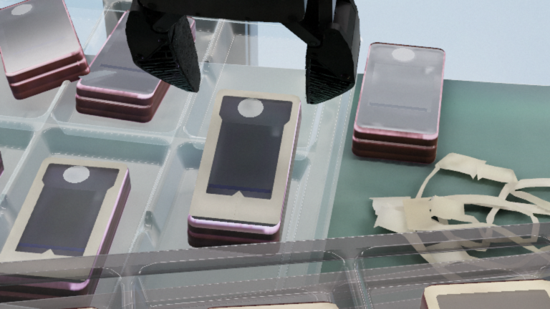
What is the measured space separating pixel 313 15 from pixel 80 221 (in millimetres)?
176

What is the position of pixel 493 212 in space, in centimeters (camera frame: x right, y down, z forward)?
(12.6, 3.4, 62.5)

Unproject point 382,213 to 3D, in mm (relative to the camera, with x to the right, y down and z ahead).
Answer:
(62, 34, 619)

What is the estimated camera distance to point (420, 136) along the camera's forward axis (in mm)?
659

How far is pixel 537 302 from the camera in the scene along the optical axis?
1.320 feet

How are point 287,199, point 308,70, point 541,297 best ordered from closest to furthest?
point 541,297
point 308,70
point 287,199

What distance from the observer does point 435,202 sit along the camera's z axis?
2.056 ft

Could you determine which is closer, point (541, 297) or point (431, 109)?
point (541, 297)

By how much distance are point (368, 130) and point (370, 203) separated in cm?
5.1

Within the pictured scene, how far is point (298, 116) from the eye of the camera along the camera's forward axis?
0.644m

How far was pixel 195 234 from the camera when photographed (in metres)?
0.599

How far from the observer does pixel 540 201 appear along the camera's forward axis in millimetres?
634

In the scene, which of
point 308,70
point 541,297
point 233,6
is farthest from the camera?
point 308,70

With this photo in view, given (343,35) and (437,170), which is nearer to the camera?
(343,35)

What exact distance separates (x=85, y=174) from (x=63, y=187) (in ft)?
0.053

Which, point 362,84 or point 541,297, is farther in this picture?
point 362,84

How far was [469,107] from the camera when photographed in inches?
28.06

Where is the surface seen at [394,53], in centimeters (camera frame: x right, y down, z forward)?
(8.1, -6.9, 73.0)

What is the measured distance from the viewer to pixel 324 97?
0.602 metres

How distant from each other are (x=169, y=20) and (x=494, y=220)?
0.740 ft

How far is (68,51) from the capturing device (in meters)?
0.705

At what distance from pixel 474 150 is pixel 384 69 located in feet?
0.276

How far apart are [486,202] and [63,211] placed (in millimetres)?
243
